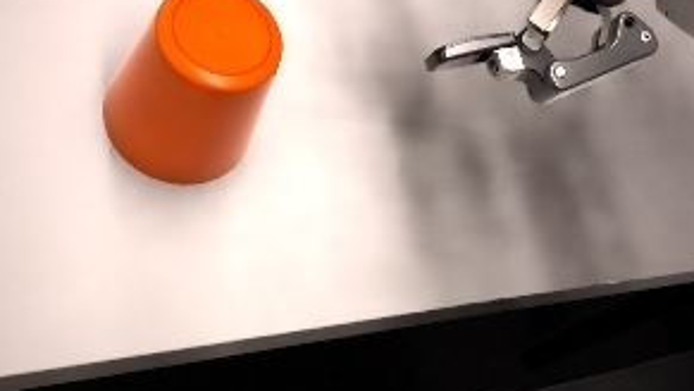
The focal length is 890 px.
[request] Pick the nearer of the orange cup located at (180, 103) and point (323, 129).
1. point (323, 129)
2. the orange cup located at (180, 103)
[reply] 2
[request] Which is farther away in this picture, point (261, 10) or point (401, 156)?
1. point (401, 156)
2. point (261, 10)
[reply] 1
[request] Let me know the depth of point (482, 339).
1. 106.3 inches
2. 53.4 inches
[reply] 2
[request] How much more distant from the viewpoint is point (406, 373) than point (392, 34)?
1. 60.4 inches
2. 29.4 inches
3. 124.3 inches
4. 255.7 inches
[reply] 2
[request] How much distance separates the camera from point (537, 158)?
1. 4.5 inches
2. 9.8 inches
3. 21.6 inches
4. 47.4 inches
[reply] 3
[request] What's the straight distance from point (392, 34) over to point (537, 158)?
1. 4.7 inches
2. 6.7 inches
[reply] 1
